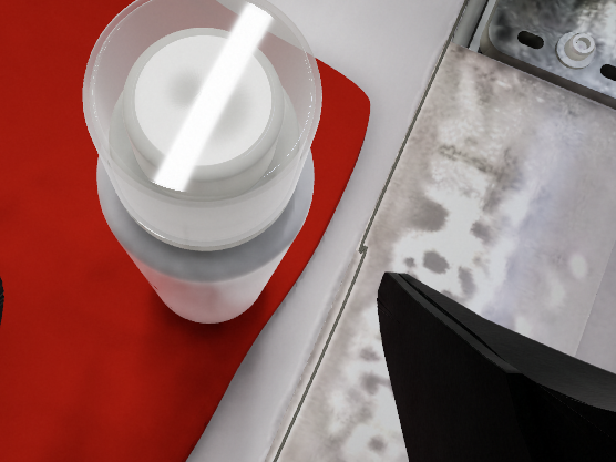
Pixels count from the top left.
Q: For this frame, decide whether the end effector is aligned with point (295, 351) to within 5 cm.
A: No.
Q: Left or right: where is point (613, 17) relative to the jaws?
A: Right.
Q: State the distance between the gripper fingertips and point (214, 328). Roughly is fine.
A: 10 cm.
